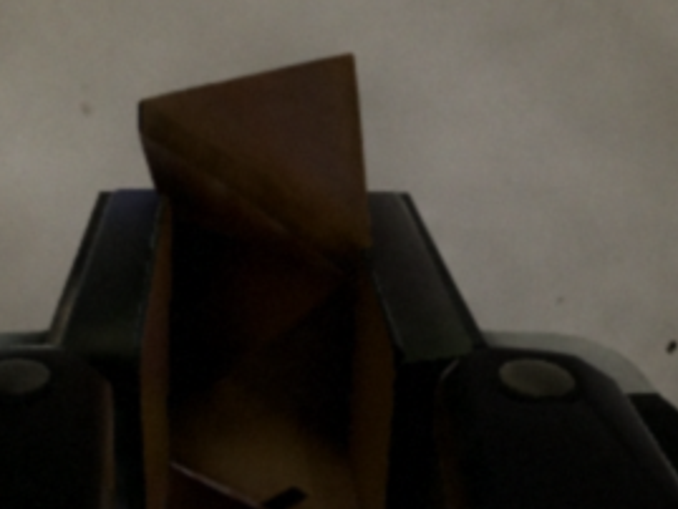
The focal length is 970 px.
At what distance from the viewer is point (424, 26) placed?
0.589 ft

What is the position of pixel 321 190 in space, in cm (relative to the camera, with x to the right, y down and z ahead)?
(-0.2, -0.6, 8.7)

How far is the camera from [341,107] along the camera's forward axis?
95 millimetres

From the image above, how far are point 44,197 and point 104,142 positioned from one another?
1.7 cm

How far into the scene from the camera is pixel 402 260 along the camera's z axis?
0.277 feet

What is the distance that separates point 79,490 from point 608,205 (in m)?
0.164

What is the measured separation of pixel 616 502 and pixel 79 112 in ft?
0.486

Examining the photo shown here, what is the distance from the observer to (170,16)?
17.4cm

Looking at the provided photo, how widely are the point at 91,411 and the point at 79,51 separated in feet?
0.433

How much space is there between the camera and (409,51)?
0.181 metres

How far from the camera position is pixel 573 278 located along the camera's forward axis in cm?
20.3

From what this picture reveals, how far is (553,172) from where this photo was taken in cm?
19.4

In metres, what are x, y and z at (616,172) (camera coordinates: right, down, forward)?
(0.053, -0.016, 0.195)

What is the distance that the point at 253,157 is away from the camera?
0.275ft

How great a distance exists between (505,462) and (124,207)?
0.052 m

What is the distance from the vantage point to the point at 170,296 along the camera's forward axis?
9.7 cm

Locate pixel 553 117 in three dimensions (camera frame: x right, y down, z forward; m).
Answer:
(0.040, -0.026, 0.189)

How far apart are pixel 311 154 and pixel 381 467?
0.095 feet
